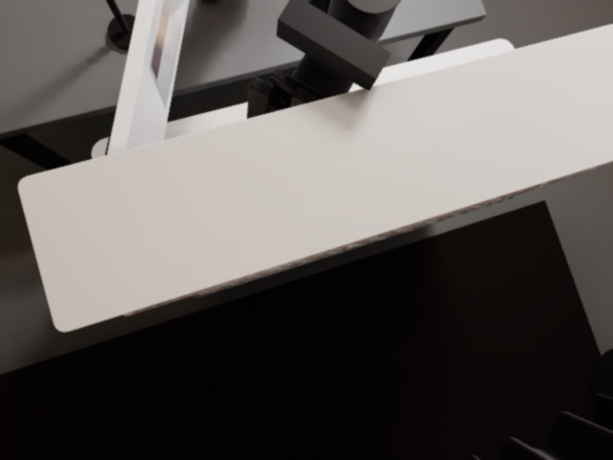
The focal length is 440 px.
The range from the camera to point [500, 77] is 0.4 metres.
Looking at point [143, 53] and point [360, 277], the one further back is point [360, 277].
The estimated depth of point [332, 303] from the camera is 1.3 metres.
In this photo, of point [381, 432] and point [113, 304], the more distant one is point [381, 432].
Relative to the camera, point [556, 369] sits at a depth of 1.3 metres.
